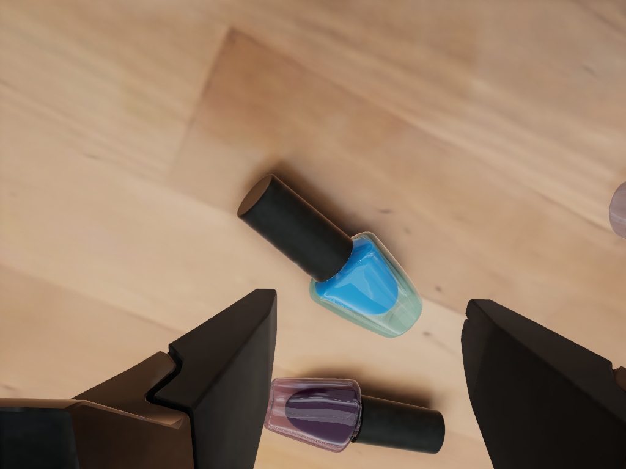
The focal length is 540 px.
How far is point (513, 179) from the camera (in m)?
0.160
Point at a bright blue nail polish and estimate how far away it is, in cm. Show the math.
Position in the image: (383, 309)
Edges: (345, 319), (398, 263)
Size in the image = sqrt((398 - 345)**2 + (319 - 263)**2) = 77 px
Physical size ~ 2.3 cm
Distance from the camera = focal length * physical size / size in the image = 540 * 2.3 / 77 = 16.1 cm
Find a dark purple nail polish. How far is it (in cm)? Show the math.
Position in the image: (318, 423)
Edges: (308, 444), (320, 378)
Size in the image = sqrt((320 - 308)**2 + (444 - 378)**2) = 67 px
Physical size ~ 2.3 cm
Distance from the camera = focal length * physical size / size in the image = 540 * 2.3 / 67 = 18.5 cm
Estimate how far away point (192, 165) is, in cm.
15.3
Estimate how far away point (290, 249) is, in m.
0.148
